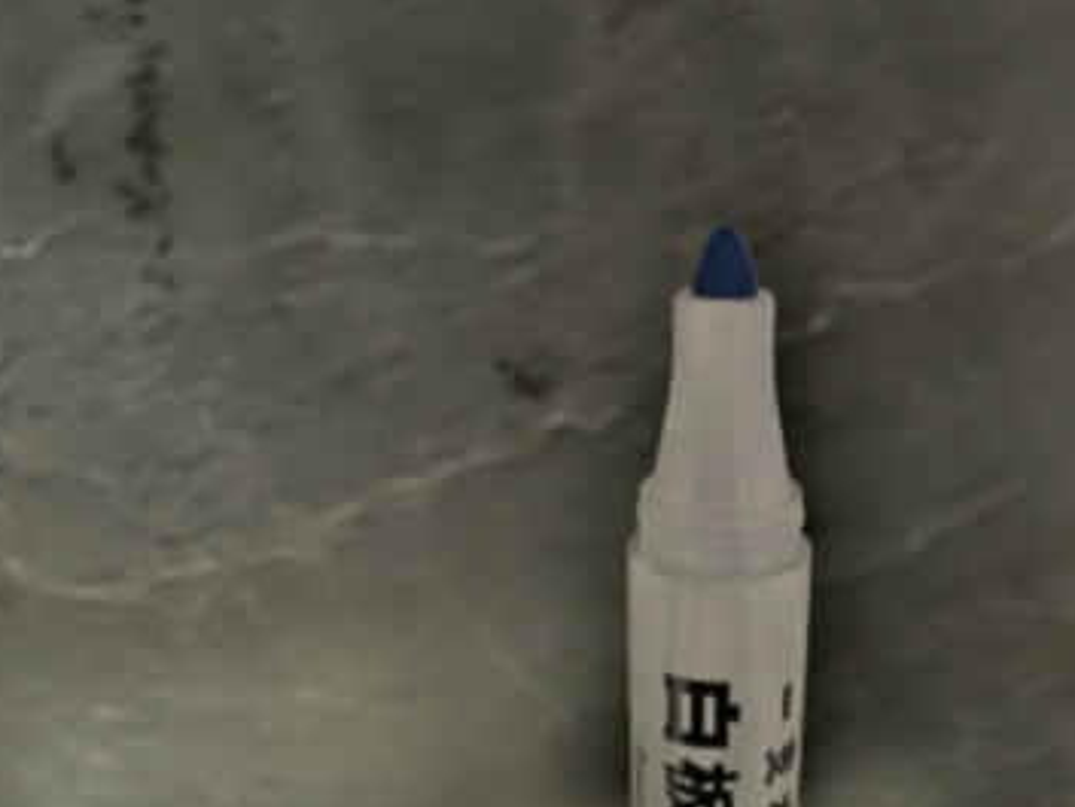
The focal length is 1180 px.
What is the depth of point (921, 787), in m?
0.105
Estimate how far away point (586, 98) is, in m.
0.081
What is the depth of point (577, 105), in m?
0.081
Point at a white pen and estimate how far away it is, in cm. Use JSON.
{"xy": [726, 592], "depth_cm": 8.1}
